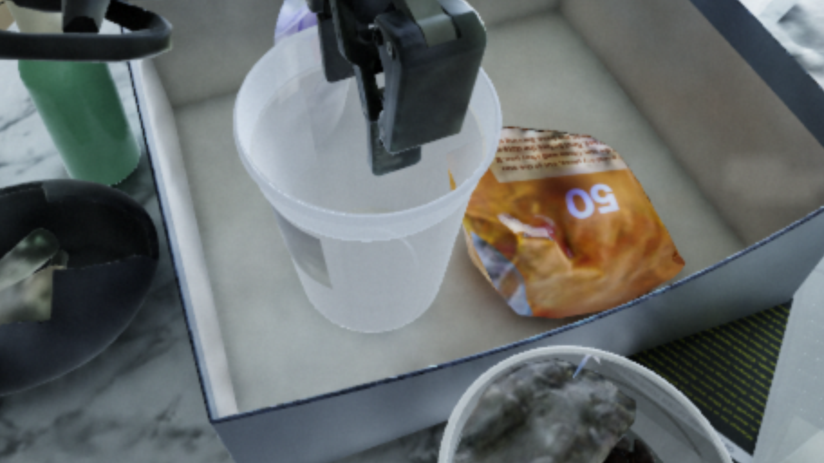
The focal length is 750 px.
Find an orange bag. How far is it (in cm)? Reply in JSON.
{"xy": [599, 234], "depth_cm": 37.2}
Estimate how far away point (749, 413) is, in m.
0.375
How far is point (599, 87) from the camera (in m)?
0.519
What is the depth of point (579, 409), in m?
0.261
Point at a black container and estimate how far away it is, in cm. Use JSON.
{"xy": [17, 299], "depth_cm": 37.2}
